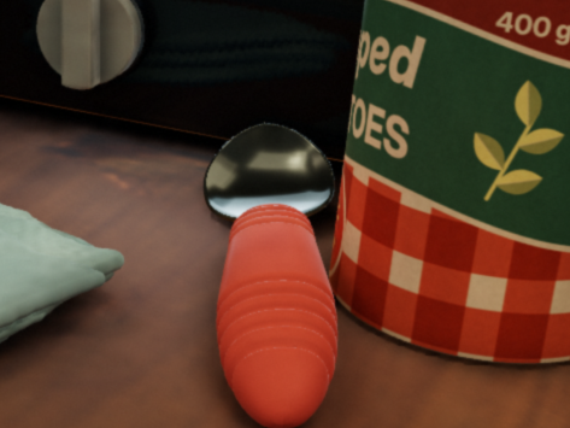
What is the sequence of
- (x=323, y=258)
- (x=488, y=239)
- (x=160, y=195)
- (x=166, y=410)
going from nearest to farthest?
(x=166, y=410) → (x=488, y=239) → (x=323, y=258) → (x=160, y=195)

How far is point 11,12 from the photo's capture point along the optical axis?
394 mm

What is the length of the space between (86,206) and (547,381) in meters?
0.120

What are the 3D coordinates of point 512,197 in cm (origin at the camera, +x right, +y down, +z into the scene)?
(4.3, -0.3, 28.1)

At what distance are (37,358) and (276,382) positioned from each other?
4.9cm

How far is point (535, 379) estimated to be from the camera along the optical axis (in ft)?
0.957

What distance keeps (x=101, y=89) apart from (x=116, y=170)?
1.16 inches

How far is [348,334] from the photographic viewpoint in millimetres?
301

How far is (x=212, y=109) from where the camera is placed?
38.7 cm

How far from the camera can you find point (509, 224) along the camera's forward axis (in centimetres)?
28.3

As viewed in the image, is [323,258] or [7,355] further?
[323,258]

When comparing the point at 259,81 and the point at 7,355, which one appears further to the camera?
the point at 259,81

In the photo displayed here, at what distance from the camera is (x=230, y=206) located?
356mm

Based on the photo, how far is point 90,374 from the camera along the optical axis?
0.274 meters

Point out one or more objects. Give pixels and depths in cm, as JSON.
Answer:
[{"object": "red-handled spoon", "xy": [291, 280], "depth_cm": 27.8}]

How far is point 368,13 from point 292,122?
3.55 inches

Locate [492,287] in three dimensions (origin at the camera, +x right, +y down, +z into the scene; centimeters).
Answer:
(4.0, 1.4, 28.8)

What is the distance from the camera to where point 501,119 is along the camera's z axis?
0.276 metres
